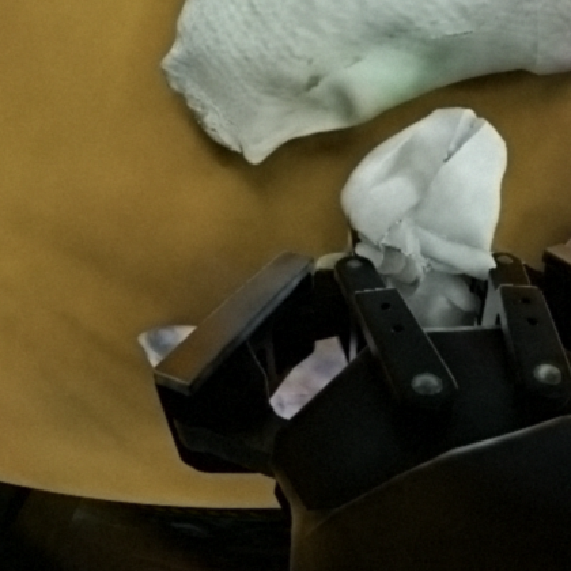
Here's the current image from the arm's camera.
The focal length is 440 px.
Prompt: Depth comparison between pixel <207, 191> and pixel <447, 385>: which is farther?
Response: Pixel <207, 191>

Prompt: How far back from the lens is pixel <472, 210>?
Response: About 122mm

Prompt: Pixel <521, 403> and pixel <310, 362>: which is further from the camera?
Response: Pixel <310, 362>

